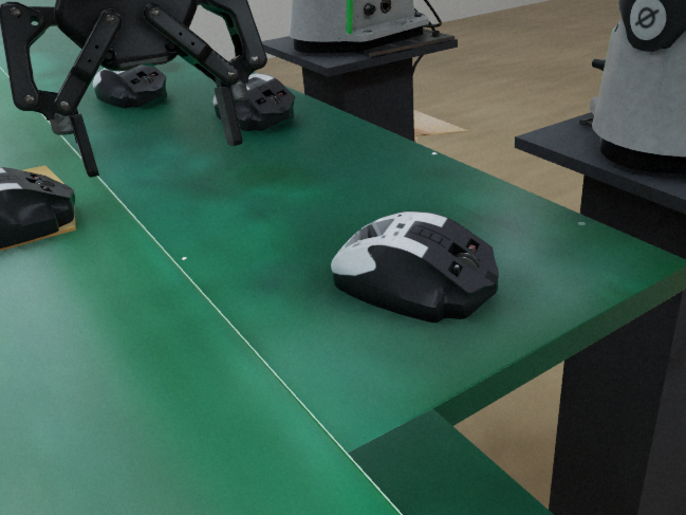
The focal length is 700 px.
the depth at the surface at column 624, row 509? (Unit: inches) Format: JSON
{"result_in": 32.6}
How far does the surface at column 239, row 63 lie from the point of view of this shot? (Unit: inches) Format: JSON
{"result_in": 18.2}
The surface at column 587, row 178 and the surface at column 13, row 68: which of them is farther from the lens? Format: JSON
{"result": "surface at column 587, row 178"}
how far is it the surface at column 630, row 465 to the surface at column 239, row 63
(Unit: inches) Format: JSON
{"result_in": 25.2}
Range to the surface at column 630, row 465? (Unit: inches) Format: JSON
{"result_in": 31.3}
What depth would a depth sensor at the camera report for the surface at column 618, row 436? (Unit: inches) Format: JSON
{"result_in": 31.3}
